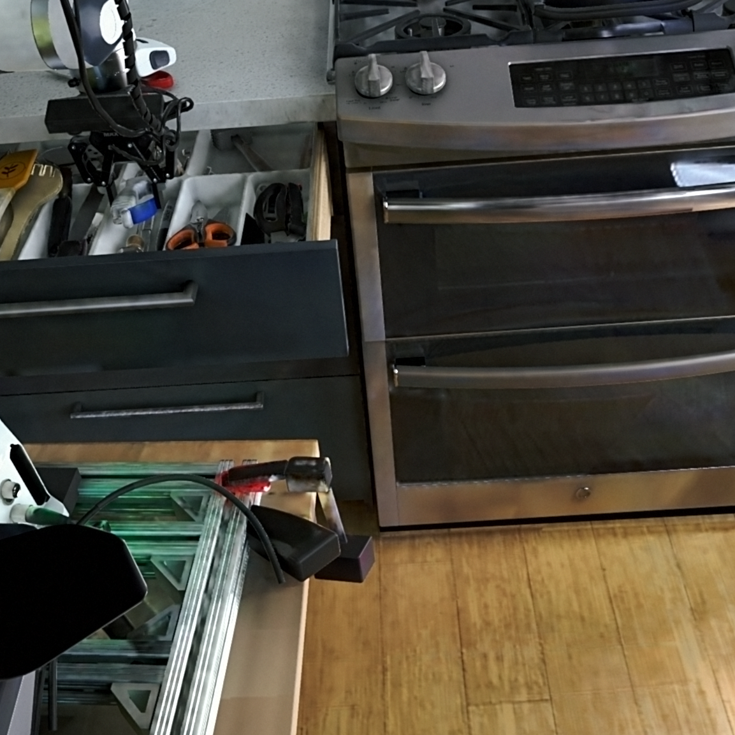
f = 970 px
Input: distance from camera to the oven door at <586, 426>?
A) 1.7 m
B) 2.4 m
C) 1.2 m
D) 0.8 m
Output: A)
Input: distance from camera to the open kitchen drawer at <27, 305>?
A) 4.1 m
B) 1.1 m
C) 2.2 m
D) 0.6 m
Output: B)
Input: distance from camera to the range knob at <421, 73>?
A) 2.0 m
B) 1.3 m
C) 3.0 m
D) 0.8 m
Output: B)
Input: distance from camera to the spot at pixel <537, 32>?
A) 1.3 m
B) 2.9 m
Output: A)
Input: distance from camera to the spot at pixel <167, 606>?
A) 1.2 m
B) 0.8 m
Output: B)
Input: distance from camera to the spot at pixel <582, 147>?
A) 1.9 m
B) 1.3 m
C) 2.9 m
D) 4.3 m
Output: B)
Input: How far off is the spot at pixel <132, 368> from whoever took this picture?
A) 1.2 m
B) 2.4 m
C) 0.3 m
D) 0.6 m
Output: A)
